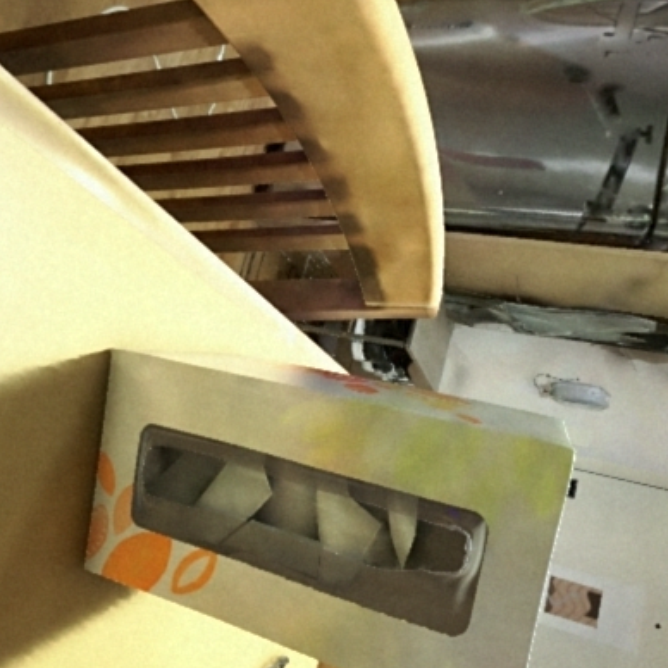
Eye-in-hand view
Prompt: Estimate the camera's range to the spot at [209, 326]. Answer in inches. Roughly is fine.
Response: Approximately 14 in.

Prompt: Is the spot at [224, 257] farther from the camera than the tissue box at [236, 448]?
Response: Yes.

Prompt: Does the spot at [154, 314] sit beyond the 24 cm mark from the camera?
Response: Yes.

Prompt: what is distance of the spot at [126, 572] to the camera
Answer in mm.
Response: Approximately 271 mm.

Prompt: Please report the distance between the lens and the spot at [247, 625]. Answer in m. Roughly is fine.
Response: Approximately 0.24 m.

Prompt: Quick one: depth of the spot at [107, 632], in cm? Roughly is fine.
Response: Approximately 31 cm.

